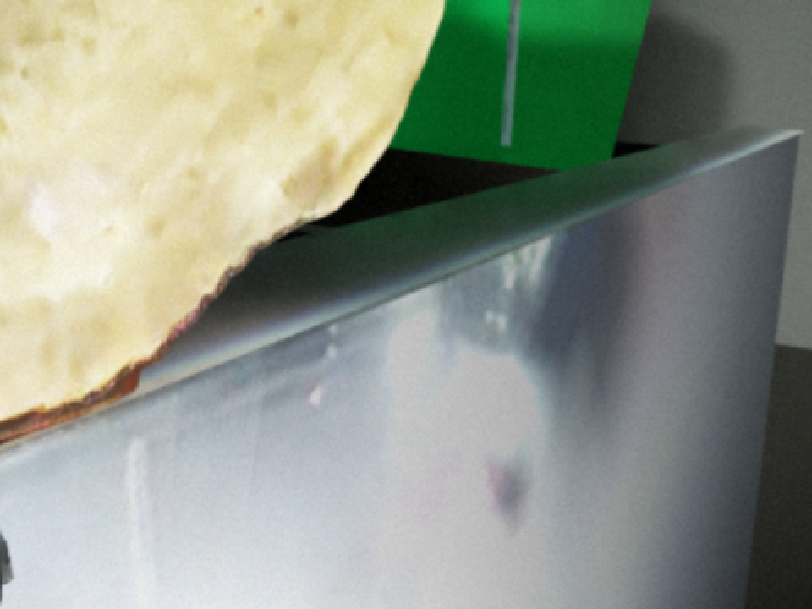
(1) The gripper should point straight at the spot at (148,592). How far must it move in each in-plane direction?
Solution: 6.3 inches left and 8.7 inches down
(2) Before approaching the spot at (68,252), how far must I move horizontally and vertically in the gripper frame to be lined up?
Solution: 6.4 inches left and 2.3 inches down
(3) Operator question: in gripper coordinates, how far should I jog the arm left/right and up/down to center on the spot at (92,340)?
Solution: 6.4 inches left and 3.8 inches down
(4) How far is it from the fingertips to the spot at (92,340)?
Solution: 12.5 inches
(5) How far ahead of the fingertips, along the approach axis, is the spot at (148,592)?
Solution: 10.1 inches
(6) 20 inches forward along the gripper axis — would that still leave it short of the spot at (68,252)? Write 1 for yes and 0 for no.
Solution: 0
